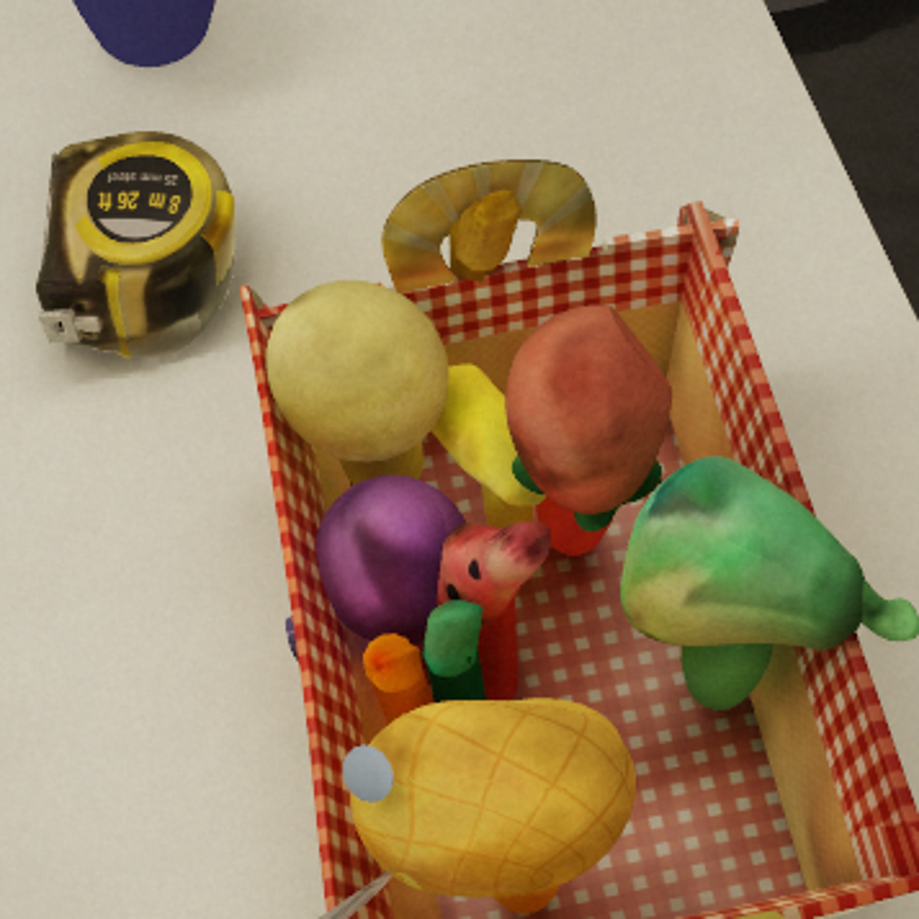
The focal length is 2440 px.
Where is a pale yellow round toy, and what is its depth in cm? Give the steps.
Position in the image: (389, 387)
Edge pixels: (270, 383), (447, 383)
Span in pixels = 447 - 270 = 177 px
Physical span ≈ 6.0 cm
Distance from the camera = focal length * physical span / span in pixels = 2440 * 6.0 / 177 = 82.7 cm
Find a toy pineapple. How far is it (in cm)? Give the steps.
Position in the image: (523, 794)
Edge pixels: (432, 703), (465, 898)
Span in pixels = sqrt((465 - 432)^2 + (898 - 703)^2) = 198 px
Physical span ≈ 6.2 cm
Distance from the camera = focal length * physical span / span in pixels = 2440 * 6.2 / 198 = 76.4 cm
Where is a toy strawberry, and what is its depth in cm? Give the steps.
Position in the image: (601, 438)
Edge pixels: (537, 327), (630, 501)
Span in pixels = sqrt((630 - 537)^2 + (501 - 327)^2) = 197 px
Physical span ≈ 6.6 cm
Distance from the camera = focal length * physical span / span in pixels = 2440 * 6.6 / 197 = 81.7 cm
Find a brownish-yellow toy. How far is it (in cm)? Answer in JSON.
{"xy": [477, 238], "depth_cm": 84.6}
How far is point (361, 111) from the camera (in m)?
1.03
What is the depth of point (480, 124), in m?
1.03
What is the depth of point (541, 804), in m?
0.73
